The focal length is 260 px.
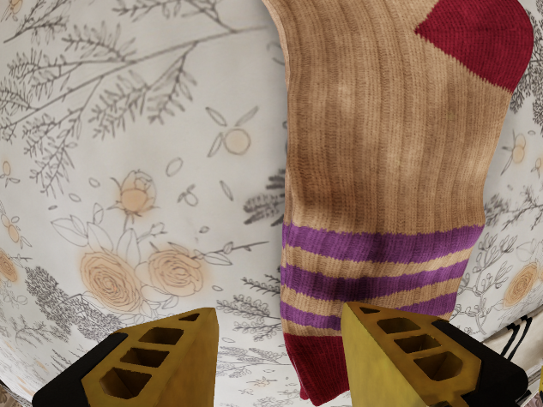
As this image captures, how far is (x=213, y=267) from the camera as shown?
0.358 ft

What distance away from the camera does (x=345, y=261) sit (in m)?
0.091

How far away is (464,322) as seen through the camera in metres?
0.128

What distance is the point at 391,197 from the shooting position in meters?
0.086

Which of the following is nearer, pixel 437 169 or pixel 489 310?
pixel 437 169

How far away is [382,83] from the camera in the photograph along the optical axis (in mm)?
74

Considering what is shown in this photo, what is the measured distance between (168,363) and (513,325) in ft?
0.792

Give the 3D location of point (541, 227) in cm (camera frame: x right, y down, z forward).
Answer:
(17.1, 1.5, 10.4)

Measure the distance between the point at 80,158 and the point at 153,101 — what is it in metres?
0.043

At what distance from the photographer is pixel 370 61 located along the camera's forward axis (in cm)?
7.1

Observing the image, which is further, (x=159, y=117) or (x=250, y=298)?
(x=250, y=298)

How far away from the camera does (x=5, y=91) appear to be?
7.7cm

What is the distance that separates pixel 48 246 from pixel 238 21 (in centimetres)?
14.4

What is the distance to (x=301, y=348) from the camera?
0.359 feet

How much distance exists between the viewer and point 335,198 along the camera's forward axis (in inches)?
3.23

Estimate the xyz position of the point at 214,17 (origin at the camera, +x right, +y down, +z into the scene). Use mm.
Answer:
(-20, -64, 74)

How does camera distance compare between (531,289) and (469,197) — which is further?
(531,289)

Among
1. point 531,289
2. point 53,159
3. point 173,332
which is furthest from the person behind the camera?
point 531,289

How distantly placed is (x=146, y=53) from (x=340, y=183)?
0.083 meters

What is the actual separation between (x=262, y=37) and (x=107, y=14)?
0.064 metres

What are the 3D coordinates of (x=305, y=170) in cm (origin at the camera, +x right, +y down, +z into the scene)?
(1.1, -1.1, 8.2)

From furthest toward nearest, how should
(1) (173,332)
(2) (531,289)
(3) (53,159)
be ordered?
(2) (531,289)
(3) (53,159)
(1) (173,332)

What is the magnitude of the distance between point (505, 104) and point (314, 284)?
106 mm
